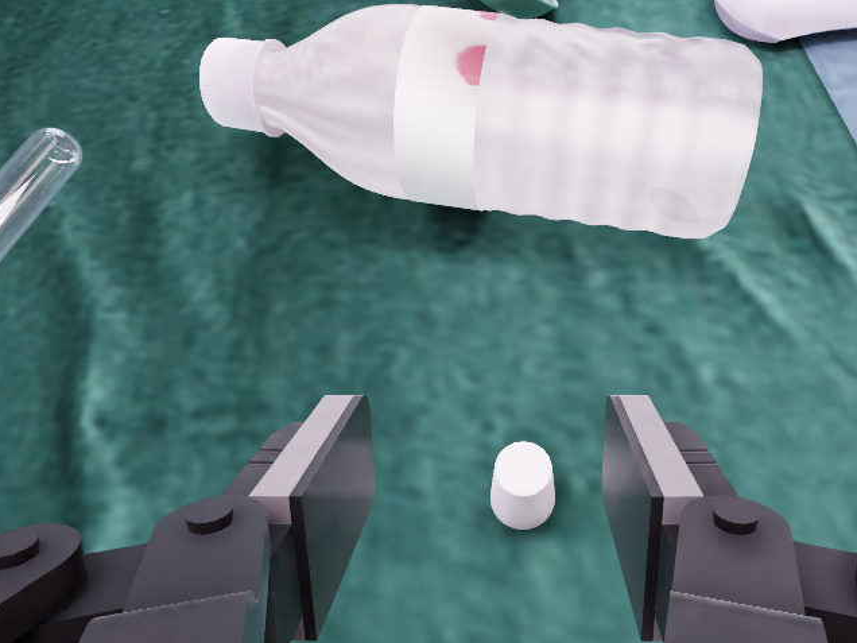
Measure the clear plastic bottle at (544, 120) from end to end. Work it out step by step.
Actual size ≈ 17.1 cm
Edge pixels: (257, 87), (754, 144)
Size in pixels = √((754 - 257)² + (144 - 87)²) = 500 px
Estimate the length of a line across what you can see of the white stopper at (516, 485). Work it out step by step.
Actual size ≈ 1.7 cm
Edge pixels: (491, 485), (553, 485)
Size in pixels = 553 - 491 = 62 px
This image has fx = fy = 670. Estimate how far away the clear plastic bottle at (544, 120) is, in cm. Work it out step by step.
Distance = focal length × actual size / size in pixels = 670 × 17.1 / 500 = 22.9 cm
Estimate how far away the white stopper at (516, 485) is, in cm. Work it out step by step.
Distance = focal length × actual size / size in pixels = 670 × 1.7 / 62 = 18.4 cm
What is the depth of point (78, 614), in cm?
6.9
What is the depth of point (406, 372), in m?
0.23
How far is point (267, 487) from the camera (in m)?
0.09
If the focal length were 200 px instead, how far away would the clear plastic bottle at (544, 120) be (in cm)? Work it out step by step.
Distance = focal length × actual size / size in pixels = 200 × 17.1 / 500 = 6.8 cm
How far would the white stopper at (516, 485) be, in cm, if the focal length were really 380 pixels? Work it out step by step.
Distance = focal length × actual size / size in pixels = 380 × 1.7 / 62 = 10.4 cm
